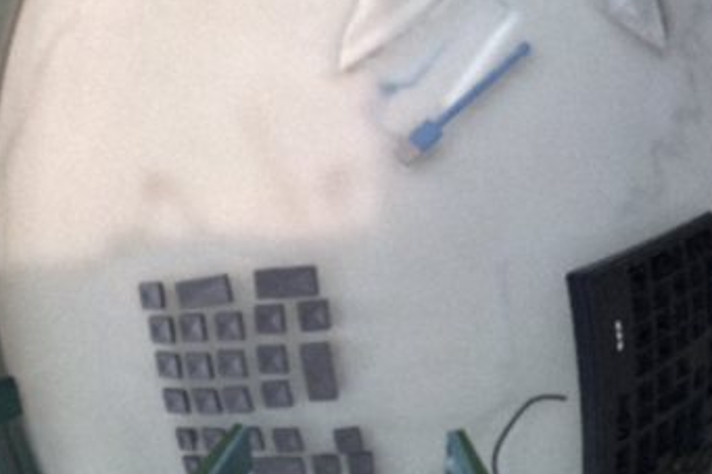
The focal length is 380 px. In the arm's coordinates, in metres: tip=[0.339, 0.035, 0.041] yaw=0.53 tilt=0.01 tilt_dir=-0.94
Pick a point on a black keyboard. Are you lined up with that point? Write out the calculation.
Black keyboard: at (639, 385)
Where the gripper would land: (354, 397)
Error right in the picture ≈ 0.177 m
Error up in the picture ≈ -0.004 m
Picture right, in the arm's axes = (cos(yaw), sin(yaw)) = (cos(0.53), sin(0.53)) = (0.863, 0.506)
Picture up, in the arm's axes = (-sin(yaw), cos(yaw)) = (-0.506, 0.863)
Move = error right × picture right + error up × picture up = 0.177 × (0.863, 0.506) + (-0.004) × (-0.506, 0.863) = (0.155, 0.086) m
Target = tip + move = (0.339, 0.035) + (0.155, 0.086) = (0.494, 0.121) m
Length of the move = √(0.155² + 0.086²) = 0.177 m
Lined up (within 0.02 m)? 0.177 ≥ 0.02, so no
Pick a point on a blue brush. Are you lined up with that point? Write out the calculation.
Blue brush: at (422, 145)
Where the gripper would land: (354, 397)
Error right in the picture ≈ 0.038 m
Error up in the picture ≈ 0.144 m
Picture right, in the arm's axes = (cos(yaw), sin(yaw)) = (cos(0.53), sin(0.53)) = (0.863, 0.506)
Picture up, in the arm's axes = (-sin(yaw), cos(yaw)) = (-0.506, 0.863)
Move = error right × picture right + error up × picture up = 0.038 × (0.863, 0.506) + 0.144 × (-0.506, 0.863) = (-0.040, 0.143) m
Target = tip + move = (0.339, 0.035) + (-0.040, 0.143) = (0.299, 0.178) m
Length of the move = √((-0.040)² + 0.143²) = 0.148 m
Lined up (within 0.02 m)? 0.148 ≥ 0.02, so no
